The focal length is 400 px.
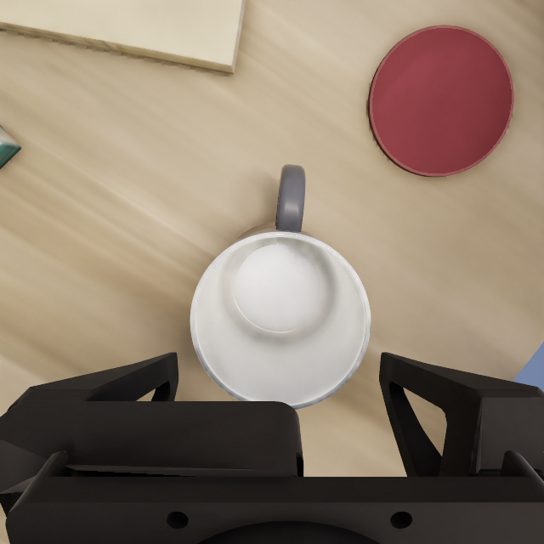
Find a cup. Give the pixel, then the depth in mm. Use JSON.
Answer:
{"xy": [289, 335], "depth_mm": 261}

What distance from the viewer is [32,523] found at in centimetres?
7.1

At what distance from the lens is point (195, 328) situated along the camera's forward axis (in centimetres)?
17.5

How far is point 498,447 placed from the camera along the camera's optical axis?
101mm

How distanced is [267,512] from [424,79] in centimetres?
26.4

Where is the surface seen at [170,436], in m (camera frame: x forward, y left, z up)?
(0.088, 0.022, -0.036)

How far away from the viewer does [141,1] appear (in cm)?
23.3

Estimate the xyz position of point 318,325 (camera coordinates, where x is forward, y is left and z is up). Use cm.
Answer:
(25.7, -3.0, -3.5)

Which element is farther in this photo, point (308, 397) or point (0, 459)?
point (308, 397)

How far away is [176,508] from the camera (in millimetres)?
70

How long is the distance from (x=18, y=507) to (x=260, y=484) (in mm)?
43

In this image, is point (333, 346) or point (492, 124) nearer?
point (333, 346)

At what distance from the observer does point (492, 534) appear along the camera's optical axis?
0.236ft

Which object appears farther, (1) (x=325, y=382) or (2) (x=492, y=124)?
(2) (x=492, y=124)

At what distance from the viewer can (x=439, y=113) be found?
0.256 m

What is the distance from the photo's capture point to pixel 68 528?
0.072 m

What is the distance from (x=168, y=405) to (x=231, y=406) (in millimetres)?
15

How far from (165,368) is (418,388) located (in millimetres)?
94
